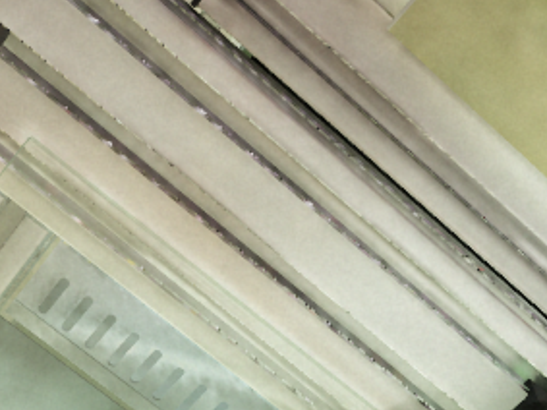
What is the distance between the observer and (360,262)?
239mm

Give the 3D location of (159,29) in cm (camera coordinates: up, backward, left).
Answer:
(5.6, -22.3, 3.6)

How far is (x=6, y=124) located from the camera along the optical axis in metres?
0.238

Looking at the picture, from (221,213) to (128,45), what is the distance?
66mm

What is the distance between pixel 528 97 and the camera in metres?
0.216

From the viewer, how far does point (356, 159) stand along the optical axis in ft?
0.814

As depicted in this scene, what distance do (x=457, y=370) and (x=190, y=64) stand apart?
5.64 inches

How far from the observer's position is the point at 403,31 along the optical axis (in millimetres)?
214

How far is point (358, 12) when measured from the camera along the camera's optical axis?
231mm

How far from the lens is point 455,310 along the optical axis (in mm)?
251

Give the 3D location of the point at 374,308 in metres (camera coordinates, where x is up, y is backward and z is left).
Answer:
(-0.037, -0.244, -0.036)

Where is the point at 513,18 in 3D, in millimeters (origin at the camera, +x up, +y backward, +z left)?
(56, -209, -73)

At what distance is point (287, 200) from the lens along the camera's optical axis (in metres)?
0.235

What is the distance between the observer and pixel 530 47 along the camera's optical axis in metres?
0.211
